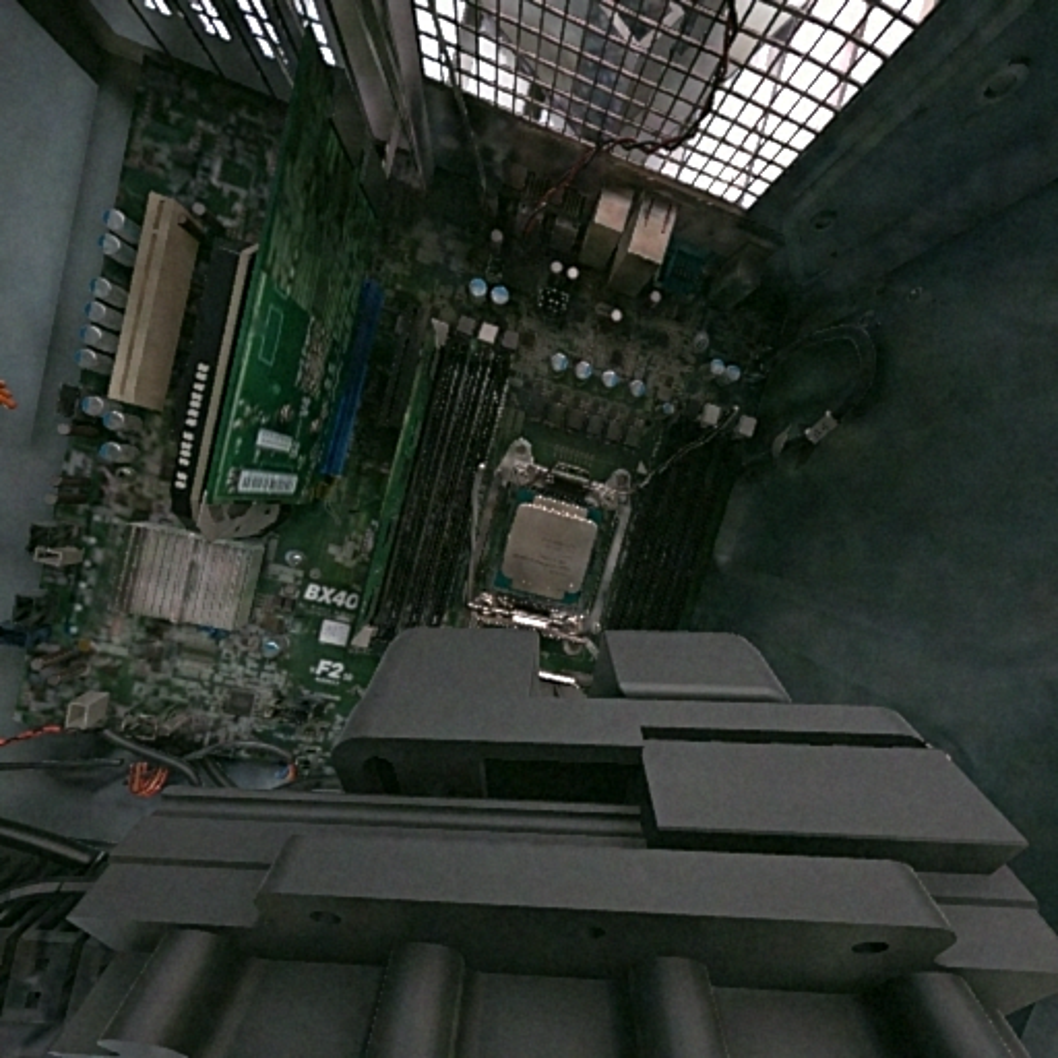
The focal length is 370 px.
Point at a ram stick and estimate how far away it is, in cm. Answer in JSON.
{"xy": [432, 354], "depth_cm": 16.1}
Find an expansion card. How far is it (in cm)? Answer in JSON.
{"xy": [251, 430], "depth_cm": 12.0}
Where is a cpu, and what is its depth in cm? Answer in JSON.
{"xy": [540, 540], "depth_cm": 18.9}
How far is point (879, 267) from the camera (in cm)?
15.3
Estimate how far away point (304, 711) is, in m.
0.183
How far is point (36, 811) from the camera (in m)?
0.189
